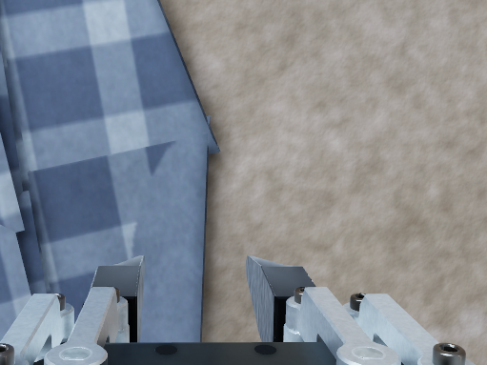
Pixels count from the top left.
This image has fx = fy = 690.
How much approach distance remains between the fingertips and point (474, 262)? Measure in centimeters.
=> 4.2 cm.
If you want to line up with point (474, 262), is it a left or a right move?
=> Right.
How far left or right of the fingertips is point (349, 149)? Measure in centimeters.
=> 6.0 cm right.
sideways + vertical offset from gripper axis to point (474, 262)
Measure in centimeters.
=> 11.6 cm right, 1.3 cm down.
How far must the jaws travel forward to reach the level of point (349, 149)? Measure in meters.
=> 0.032 m.
